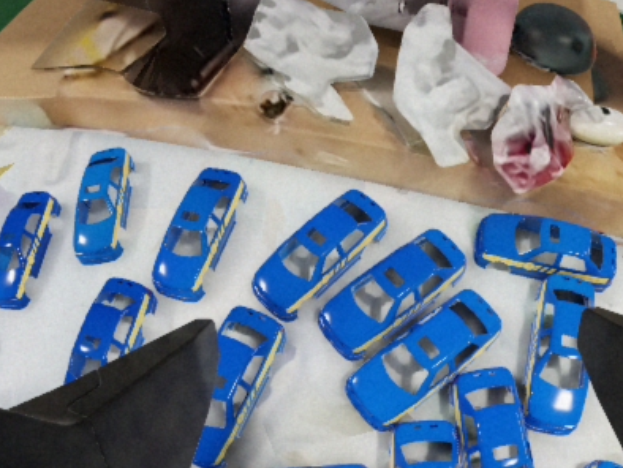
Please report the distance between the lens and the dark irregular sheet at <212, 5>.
It's roughly 22.6 inches from the lens.
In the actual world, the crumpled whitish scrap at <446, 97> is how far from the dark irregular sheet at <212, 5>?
It's about 13.6 inches.
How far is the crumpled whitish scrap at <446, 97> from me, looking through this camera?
Depth: 15.6 inches.
